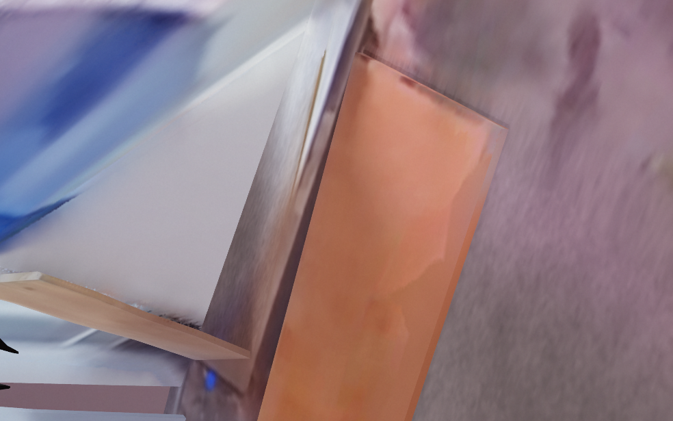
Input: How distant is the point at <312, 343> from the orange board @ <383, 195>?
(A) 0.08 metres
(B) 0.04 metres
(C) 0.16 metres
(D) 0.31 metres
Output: (D) 0.31 metres
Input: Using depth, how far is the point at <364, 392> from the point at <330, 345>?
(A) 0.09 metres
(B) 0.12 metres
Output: (B) 0.12 metres
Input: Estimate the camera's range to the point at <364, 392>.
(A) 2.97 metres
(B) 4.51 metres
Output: (B) 4.51 metres
